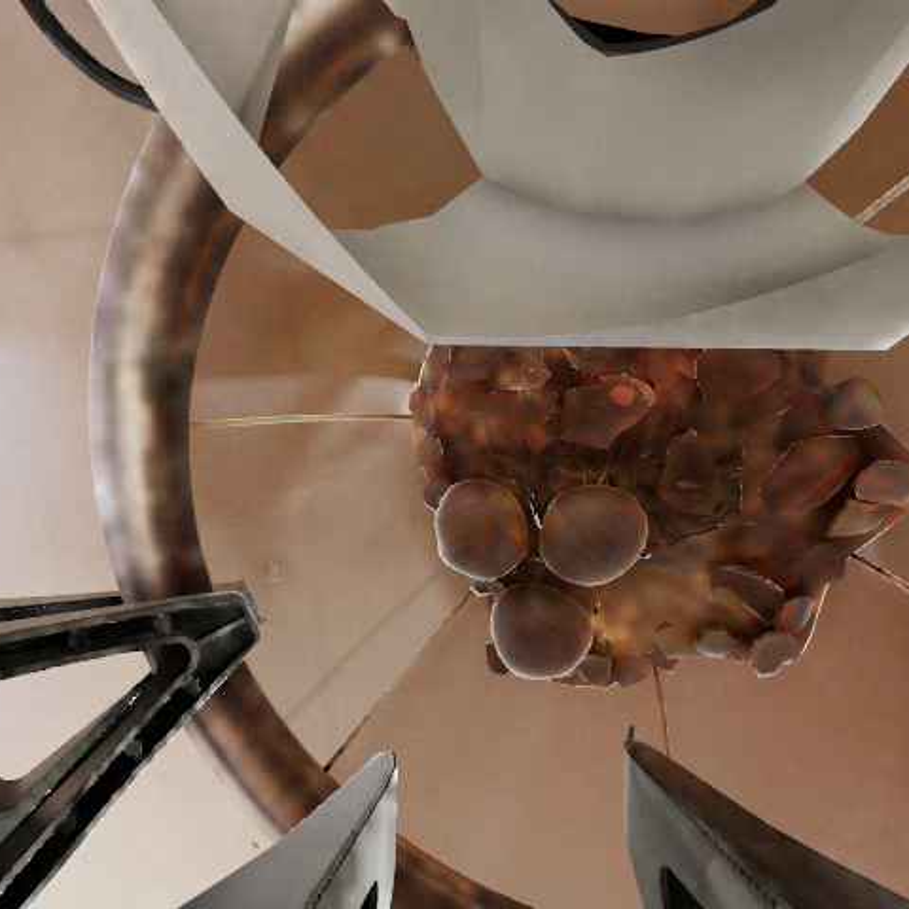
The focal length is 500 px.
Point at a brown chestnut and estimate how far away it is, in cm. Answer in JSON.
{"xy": [542, 622], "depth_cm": 13.4}
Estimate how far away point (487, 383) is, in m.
0.141
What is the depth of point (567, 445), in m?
0.137
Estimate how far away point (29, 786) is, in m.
0.110
